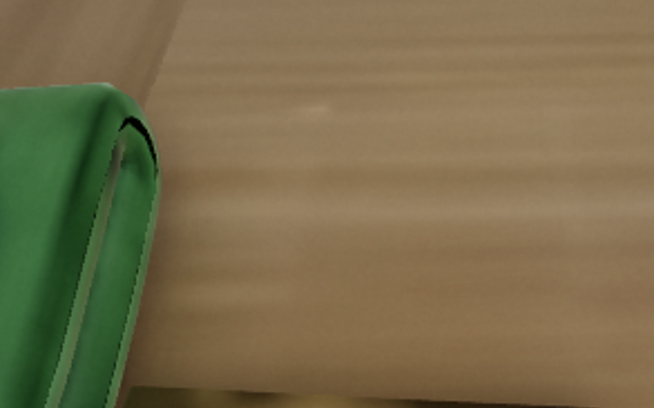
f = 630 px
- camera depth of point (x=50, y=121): 5 inches
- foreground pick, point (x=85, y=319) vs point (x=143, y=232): point (x=85, y=319)
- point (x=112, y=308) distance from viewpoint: 5 inches
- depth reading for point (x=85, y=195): 5 inches
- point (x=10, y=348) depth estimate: 4 inches
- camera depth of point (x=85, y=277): 5 inches
